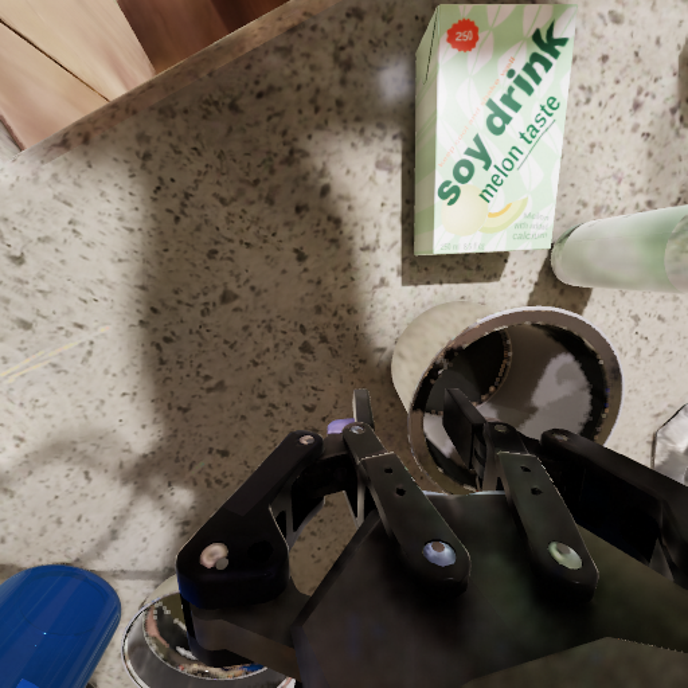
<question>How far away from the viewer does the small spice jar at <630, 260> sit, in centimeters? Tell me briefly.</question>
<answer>It's 15.7 cm away.</answer>
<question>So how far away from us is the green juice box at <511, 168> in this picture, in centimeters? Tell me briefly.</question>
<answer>About 16.3 cm from the camera.</answer>
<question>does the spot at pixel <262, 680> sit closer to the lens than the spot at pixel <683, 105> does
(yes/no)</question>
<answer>No.</answer>
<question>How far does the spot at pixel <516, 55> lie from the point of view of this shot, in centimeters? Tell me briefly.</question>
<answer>15.1 cm from the camera.</answer>
